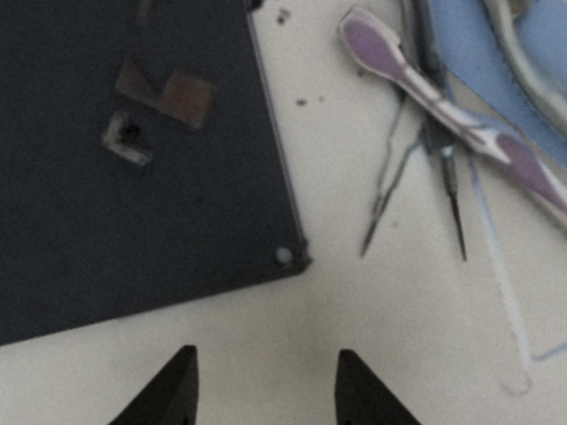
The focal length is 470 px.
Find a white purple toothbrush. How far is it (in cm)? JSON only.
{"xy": [557, 199], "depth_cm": 19.2}
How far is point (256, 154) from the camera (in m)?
0.197
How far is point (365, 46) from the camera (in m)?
0.178
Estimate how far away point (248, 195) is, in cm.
19.8
